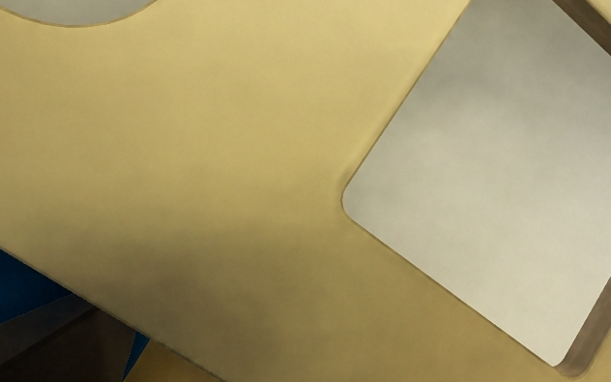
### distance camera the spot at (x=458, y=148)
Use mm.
205

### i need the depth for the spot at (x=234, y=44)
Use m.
0.058

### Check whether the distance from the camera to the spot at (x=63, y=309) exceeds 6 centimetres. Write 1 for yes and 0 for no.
1

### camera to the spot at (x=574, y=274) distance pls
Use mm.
217

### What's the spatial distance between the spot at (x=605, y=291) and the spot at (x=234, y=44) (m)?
0.050

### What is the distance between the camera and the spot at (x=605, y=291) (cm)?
7.2

